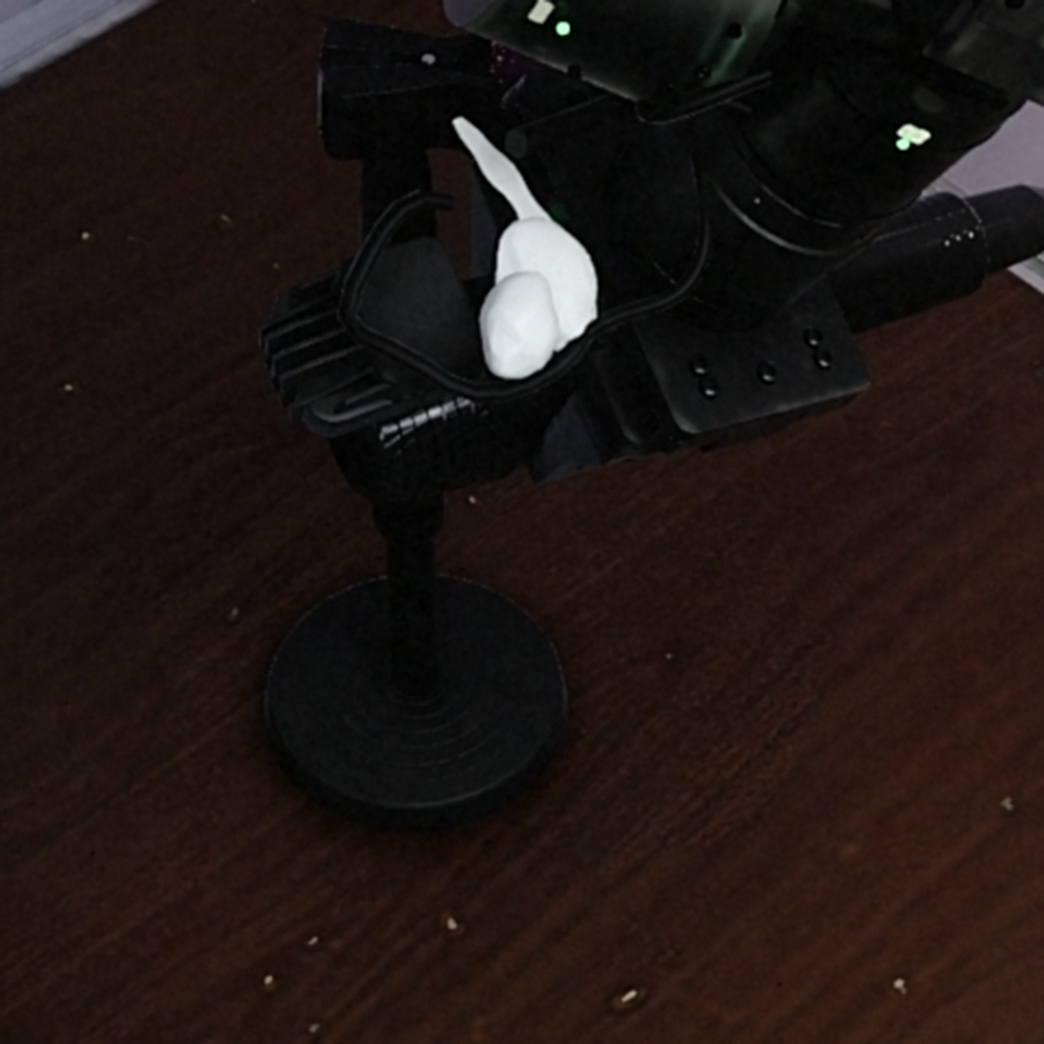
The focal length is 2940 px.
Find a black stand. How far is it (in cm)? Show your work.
Position in the image: (468, 712)
Endpoints: (280, 769), (513, 602)
Size in pixels = sqrt((513 - 280)**2 + (769 - 602)**2) = 287 px
Physical size ~ 10.9 cm
Distance = focal length * physical size / size in pixels = 2940 * 10.9 / 287 = 111.7 cm
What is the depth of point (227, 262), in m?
1.238
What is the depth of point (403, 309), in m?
0.697
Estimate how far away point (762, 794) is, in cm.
107.6
